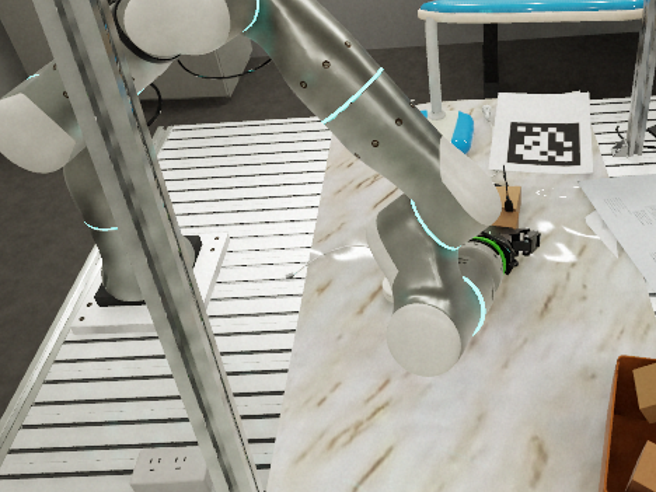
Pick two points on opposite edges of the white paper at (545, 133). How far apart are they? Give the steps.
Physical size: about 21.9 cm
Endpoints: (493, 133), (591, 133)
Size in pixels = 591 - 493 = 98 px
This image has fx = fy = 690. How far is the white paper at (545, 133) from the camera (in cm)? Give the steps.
Distance = focal length * physical size / size in pixels = 690 * 21.9 / 98 = 154.2 cm
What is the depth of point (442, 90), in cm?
311.7
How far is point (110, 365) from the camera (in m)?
1.147
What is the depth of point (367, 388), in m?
1.070
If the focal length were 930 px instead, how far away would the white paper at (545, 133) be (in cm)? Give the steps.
Distance = focal length * physical size / size in pixels = 930 * 21.9 / 98 = 207.8 cm
